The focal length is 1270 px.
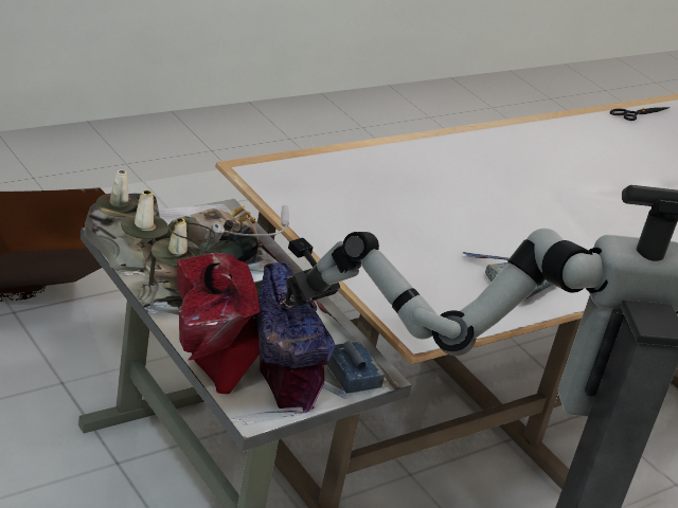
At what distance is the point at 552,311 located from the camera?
331.4 centimetres

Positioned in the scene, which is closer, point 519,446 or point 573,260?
point 573,260

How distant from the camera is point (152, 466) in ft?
12.18

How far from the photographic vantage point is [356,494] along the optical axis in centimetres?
375.7

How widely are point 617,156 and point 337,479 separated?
57.50 inches

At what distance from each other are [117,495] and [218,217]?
0.89 metres

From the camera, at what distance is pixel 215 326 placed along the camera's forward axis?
2848 millimetres

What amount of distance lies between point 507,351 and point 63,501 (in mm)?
1698

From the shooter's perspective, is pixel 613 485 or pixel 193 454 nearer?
pixel 613 485

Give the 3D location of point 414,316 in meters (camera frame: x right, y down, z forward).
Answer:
(0.159, 0.132, 2.674)

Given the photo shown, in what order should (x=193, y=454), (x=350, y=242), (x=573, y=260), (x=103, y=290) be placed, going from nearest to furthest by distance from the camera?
(x=573, y=260) → (x=350, y=242) → (x=193, y=454) → (x=103, y=290)

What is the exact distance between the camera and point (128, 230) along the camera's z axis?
3.21 meters

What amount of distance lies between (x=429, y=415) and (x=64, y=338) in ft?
3.96

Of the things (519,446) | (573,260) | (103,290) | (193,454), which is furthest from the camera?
(103,290)

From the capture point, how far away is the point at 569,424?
165.70 inches

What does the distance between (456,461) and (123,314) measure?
1223mm

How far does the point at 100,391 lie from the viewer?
3.95m

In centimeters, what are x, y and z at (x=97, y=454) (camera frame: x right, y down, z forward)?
(-69.9, 58.3, 371.6)

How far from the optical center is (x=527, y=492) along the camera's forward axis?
3.89m

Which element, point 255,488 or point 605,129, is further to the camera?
point 605,129

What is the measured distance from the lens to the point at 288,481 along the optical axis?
3748mm

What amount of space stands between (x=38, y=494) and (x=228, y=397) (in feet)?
2.88

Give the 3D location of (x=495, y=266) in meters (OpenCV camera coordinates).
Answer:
(0.415, 0.032, 3.377)
